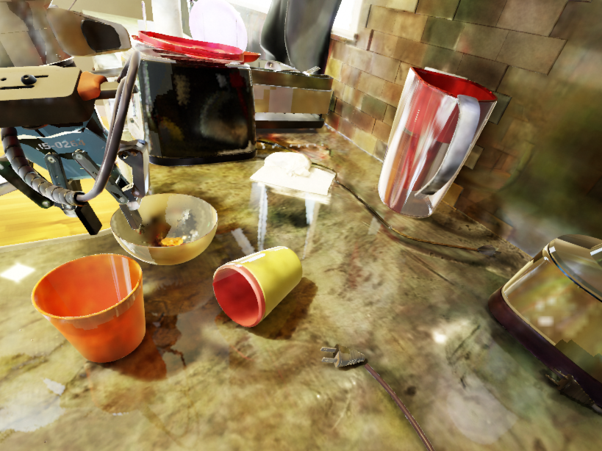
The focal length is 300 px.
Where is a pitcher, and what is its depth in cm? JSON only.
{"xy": [427, 98], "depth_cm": 48.4}
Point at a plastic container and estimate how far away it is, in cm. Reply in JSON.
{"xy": [104, 311], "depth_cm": 23.4}
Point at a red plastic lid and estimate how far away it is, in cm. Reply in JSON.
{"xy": [170, 40], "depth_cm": 59.3}
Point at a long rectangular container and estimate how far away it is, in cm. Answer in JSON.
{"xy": [320, 83], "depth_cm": 85.5}
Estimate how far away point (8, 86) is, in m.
0.196
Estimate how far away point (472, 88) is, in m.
0.575
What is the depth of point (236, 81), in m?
0.588
